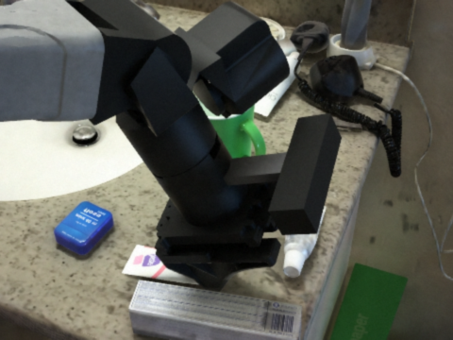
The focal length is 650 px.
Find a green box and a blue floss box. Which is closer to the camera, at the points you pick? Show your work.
Green box: pixel (375, 298), depth: about 109.3 cm
Blue floss box: pixel (88, 230), depth: about 63.5 cm
Comparison: 63.5 < 109.3
Closer: blue floss box
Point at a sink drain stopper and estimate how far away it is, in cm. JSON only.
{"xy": [85, 136], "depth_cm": 99.3}
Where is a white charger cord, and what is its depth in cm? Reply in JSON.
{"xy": [405, 77], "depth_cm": 81.1}
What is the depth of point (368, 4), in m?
0.781
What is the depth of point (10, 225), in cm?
67.3
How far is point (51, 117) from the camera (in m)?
0.371
